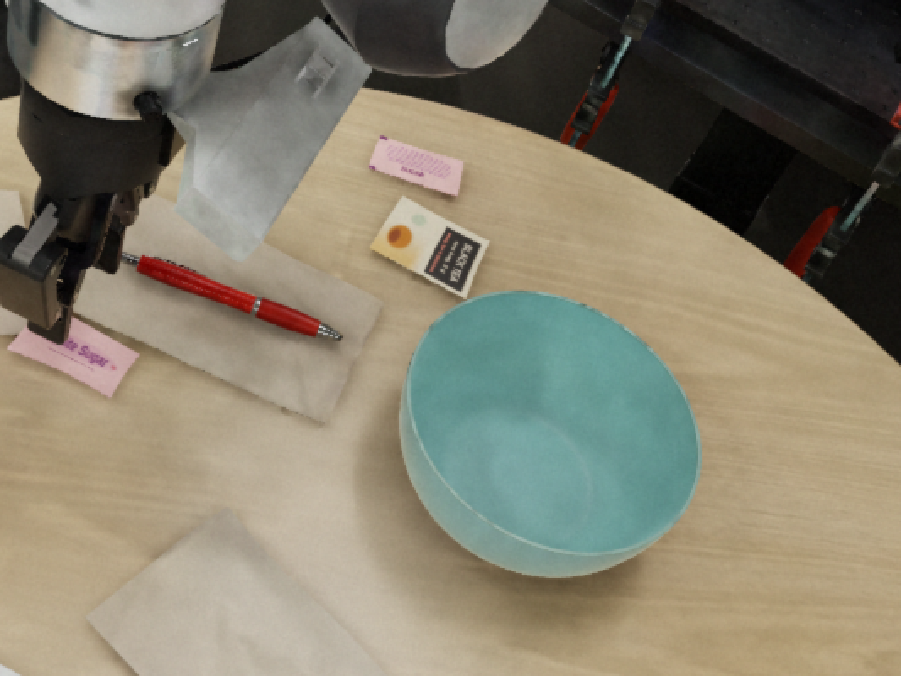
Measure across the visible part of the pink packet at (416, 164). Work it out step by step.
Actual size ≈ 6.2 cm
Edge pixels: (373, 151), (461, 179)
Apparent size = sqrt((461 - 373)^2 + (179 - 151)^2) = 92 px
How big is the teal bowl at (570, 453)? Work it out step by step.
Actual size ≈ 17.0 cm
Edge pixels: (432, 323), (653, 543)
Apparent size = sqrt((653 - 432)^2 + (543 - 323)^2) = 312 px
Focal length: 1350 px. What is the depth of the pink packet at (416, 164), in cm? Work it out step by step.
Distance from the camera = focal length * actual size / apparent size = 1350 * 6.2 / 92 = 91.0 cm
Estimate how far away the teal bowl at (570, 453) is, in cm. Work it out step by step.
Distance from the camera = focal length * actual size / apparent size = 1350 * 17.0 / 312 = 73.6 cm
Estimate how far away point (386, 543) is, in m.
0.730
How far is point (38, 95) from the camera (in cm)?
57.9
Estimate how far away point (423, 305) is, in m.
0.844
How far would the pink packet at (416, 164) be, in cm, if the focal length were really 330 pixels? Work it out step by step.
Distance from the camera = focal length * actual size / apparent size = 330 * 6.2 / 92 = 22.2 cm
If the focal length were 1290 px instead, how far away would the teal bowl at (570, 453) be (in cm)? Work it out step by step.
Distance from the camera = focal length * actual size / apparent size = 1290 * 17.0 / 312 = 70.3 cm
